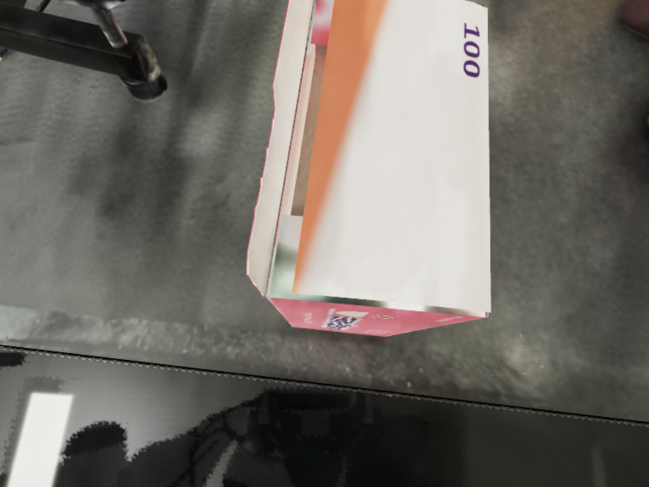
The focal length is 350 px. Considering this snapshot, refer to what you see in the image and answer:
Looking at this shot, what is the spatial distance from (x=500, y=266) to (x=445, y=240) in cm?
18.4

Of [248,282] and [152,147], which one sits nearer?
[248,282]

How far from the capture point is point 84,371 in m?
0.23

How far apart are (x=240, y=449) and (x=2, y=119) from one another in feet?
1.05

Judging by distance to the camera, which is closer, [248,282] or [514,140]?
[248,282]

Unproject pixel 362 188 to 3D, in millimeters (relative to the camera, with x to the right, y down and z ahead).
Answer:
(12, -17, 113)

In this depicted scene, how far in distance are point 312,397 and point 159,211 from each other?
0.585ft

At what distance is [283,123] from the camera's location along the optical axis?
0.10 metres

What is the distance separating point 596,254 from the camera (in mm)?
271

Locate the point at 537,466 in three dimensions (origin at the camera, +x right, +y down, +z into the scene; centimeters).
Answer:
(13.5, 14.2, 22.2)

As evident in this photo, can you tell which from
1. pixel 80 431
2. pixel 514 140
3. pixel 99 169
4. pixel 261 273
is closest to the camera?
pixel 261 273

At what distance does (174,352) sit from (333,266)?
185mm

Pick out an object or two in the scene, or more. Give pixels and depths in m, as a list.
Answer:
- sweetener box (411, 90): 0.125 m

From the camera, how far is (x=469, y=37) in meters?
0.13

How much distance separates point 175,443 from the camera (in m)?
0.22

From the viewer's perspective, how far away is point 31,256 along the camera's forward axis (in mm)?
256

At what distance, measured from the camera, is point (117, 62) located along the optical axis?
0.23 m

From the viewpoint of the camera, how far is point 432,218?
4.36 inches
